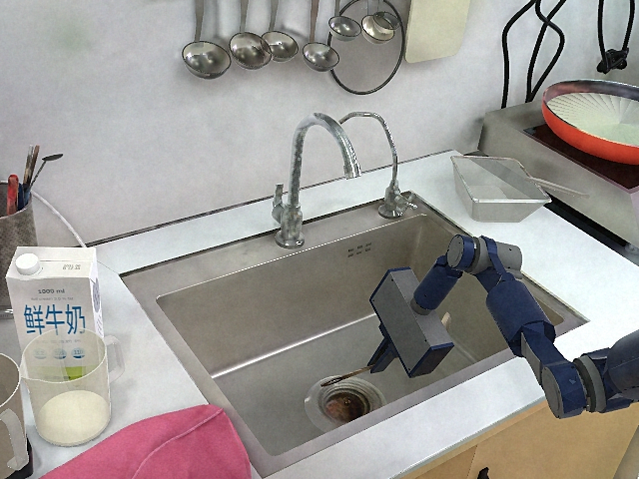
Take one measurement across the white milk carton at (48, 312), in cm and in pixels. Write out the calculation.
Physical size ≈ 9.9 cm
Endpoints: (14, 316), (100, 308)
Size in the image = √((100 - 14)² + (316 - 308)²) = 86 px
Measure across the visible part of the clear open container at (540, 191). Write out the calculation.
Physical size ≈ 25.5 cm
Endpoints: (455, 187), (589, 194)
Size in the image = √((589 - 455)² + (194 - 187)²) = 134 px
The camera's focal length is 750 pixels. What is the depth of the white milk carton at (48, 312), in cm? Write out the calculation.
Depth = focal length · physical size / size in the image = 750 · 9.9 / 86 = 86.3 cm
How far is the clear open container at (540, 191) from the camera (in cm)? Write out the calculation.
Depth = focal length · physical size / size in the image = 750 · 25.5 / 134 = 142.7 cm
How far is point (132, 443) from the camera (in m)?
0.903
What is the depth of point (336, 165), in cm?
146.8
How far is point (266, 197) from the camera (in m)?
1.403
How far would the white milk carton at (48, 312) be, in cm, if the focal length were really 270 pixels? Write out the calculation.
Depth = focal length · physical size / size in the image = 270 · 9.9 / 86 = 31.1 cm
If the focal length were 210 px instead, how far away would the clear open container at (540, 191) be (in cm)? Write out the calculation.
Depth = focal length · physical size / size in the image = 210 · 25.5 / 134 = 40.0 cm
